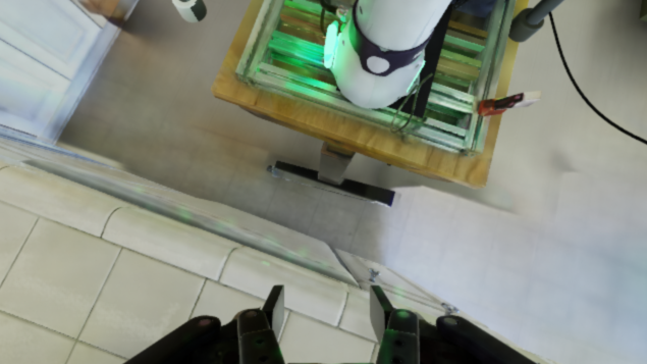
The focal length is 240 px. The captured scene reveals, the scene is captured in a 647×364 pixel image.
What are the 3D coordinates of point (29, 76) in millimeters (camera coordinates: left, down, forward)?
(1264, -453, 1046)

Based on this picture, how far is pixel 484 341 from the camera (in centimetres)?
8.7

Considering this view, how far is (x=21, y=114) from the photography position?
1.069 m

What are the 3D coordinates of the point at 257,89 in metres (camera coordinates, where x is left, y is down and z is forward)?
(0.138, -0.194, 0.507)

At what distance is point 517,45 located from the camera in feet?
1.799

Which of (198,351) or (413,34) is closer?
(198,351)

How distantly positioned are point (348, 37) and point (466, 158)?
33.3 cm

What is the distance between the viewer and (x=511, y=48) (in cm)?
54.7

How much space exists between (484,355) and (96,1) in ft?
6.084

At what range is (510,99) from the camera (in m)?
0.396

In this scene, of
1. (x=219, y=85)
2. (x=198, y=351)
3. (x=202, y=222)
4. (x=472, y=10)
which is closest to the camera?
(x=198, y=351)

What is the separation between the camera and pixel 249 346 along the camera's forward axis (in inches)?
3.01

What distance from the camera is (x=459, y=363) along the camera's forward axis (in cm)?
9.3

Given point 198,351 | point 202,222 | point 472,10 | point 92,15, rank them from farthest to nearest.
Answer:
point 92,15 → point 472,10 → point 202,222 → point 198,351

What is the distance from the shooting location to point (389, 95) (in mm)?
440

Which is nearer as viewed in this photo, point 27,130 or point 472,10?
point 472,10

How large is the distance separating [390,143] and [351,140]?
82 millimetres

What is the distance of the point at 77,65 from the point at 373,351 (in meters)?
1.746

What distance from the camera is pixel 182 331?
0.306 feet

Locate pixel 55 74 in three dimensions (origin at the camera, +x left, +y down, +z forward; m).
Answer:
(1.242, -0.498, 1.128)

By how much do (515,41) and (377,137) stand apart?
0.395 m

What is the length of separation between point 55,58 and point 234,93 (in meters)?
1.257

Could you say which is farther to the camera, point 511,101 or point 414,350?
point 511,101
